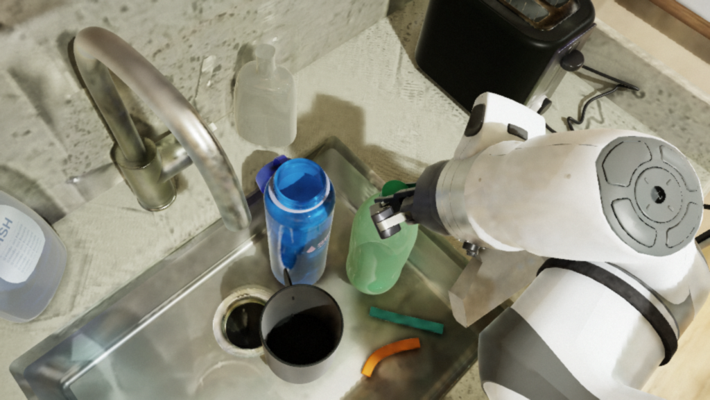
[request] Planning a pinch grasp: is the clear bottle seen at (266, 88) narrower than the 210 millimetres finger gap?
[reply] Yes.
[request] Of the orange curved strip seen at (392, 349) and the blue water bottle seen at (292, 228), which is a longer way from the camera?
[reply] orange curved strip
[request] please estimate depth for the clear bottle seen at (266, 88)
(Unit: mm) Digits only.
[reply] 668
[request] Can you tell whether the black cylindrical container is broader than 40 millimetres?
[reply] Yes.
